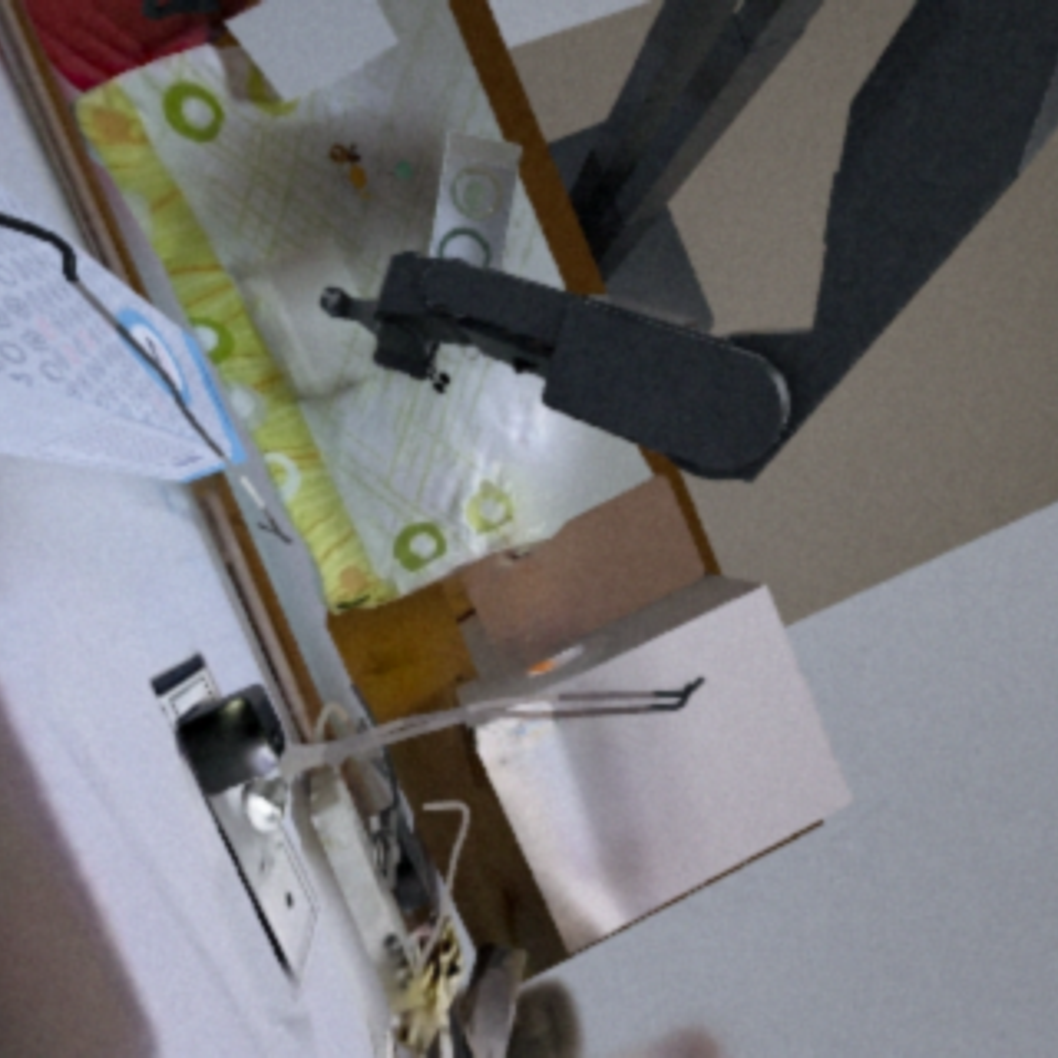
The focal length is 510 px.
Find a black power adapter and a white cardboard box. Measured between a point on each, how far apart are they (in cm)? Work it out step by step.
Black power adapter: pixel (226, 755), depth ≈ 39.7 cm
White cardboard box: pixel (497, 223), depth ≈ 71.6 cm
Gap across the image ≈ 64.4 cm
Depth gap = 71.6 − 39.7 = 31.9 cm
Total distance = √(gap across the image² + depth gap²) = √(64.4² + 31.9²) = 71.9 cm
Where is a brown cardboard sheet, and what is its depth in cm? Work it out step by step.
Location: (520, 603)
Edge pixels: (459, 630), (687, 523)
Span in pixels = √((687 − 459)² + (630 − 523)²) = 252 px
Actual span ≈ 35.2 cm
Depth = focal length × actual span ÷ span in pixels = 510 × 35.2 ÷ 252 = 71.2 cm
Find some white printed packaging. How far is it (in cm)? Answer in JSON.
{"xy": [4, 378], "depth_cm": 25.7}
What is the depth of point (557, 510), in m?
0.706
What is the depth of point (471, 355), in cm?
72.1
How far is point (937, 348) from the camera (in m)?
1.606
